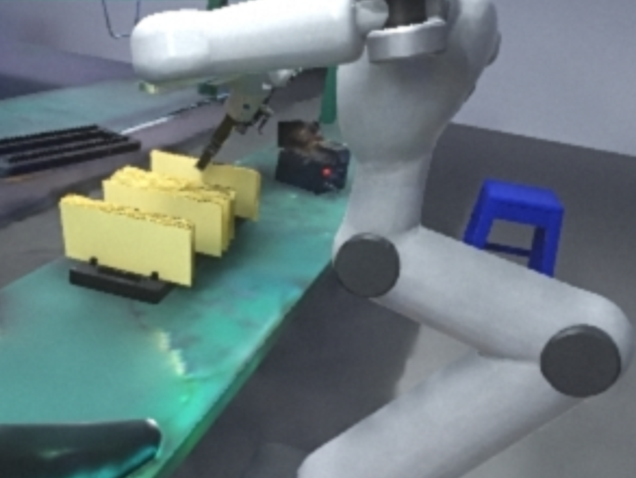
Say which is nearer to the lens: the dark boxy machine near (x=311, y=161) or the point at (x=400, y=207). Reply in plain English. Out of the dark boxy machine near (x=311, y=161) and the point at (x=400, y=207), closest to the camera is the point at (x=400, y=207).
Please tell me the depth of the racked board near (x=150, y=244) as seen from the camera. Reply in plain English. In camera coordinates, the racked board near (x=150, y=244) has a depth of 1.20 m.
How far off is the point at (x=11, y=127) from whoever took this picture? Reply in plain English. The point at (x=11, y=127) has a depth from the camera of 2.04 m.
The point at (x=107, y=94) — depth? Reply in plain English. From the viewpoint of this photo, the point at (x=107, y=94) is 2.62 m away.
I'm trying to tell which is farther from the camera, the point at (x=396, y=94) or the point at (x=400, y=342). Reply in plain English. Out of the point at (x=396, y=94) and the point at (x=400, y=342), the one further from the camera is the point at (x=400, y=342).
